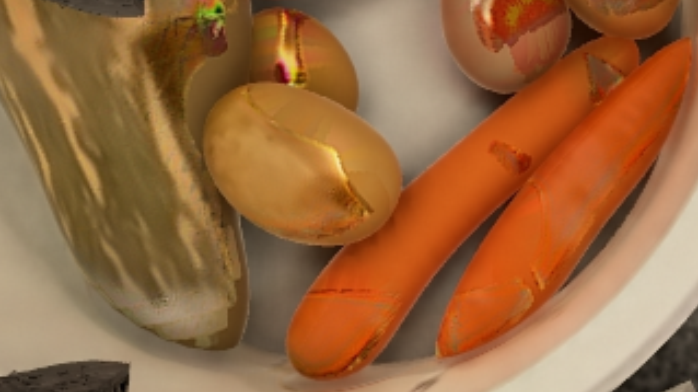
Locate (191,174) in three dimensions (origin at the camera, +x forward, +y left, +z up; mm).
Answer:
(280, 42, 6)

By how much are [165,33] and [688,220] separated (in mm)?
146

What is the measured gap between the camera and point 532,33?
266 mm

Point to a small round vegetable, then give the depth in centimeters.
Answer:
(495, 20), 26.7 centimeters

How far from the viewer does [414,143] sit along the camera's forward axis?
30.7cm

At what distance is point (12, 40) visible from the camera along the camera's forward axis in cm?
26.9

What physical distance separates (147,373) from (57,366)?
79mm

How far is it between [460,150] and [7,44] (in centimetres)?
12.2

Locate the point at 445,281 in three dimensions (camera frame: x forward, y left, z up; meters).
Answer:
(0.300, -0.030, -0.027)

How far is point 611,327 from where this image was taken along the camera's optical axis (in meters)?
0.199

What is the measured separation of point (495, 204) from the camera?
0.928 ft

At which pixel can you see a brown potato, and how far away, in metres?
(287, 150), 0.262 metres

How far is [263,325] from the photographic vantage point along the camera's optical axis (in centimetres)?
31.5

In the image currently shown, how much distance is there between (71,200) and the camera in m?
0.281

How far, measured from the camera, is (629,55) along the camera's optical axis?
273 millimetres

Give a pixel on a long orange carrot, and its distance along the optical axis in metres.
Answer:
(543, 237), 0.266 metres

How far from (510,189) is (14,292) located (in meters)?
0.137
